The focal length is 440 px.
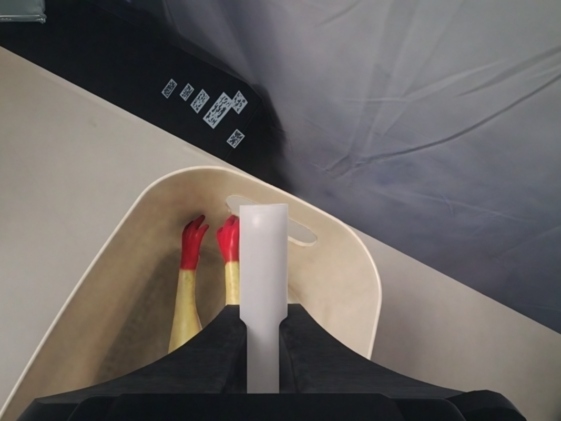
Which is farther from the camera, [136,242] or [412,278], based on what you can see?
[412,278]

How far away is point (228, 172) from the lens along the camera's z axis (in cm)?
30.9

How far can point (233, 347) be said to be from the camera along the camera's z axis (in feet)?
0.268

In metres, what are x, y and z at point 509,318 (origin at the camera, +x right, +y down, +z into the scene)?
(0.251, 0.118, 0.485)

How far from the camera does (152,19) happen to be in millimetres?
775

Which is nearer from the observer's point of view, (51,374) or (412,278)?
(51,374)

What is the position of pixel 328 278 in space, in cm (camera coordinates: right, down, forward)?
(3.9, 5.6, 36.0)

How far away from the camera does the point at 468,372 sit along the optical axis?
44.6 centimetres

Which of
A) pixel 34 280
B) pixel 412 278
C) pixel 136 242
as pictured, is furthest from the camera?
pixel 412 278

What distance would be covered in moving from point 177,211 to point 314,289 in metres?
0.138

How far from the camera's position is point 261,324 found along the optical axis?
9.6cm

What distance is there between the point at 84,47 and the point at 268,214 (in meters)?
0.678

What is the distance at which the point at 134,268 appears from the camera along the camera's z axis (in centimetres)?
33.3

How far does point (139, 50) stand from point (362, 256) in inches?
21.11

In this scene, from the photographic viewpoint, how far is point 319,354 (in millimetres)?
76

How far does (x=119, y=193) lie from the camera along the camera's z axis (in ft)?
1.430

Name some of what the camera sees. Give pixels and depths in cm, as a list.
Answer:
- headless yellow rubber chicken [192, 233]: 34.5 cm

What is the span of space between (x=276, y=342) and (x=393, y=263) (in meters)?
0.402
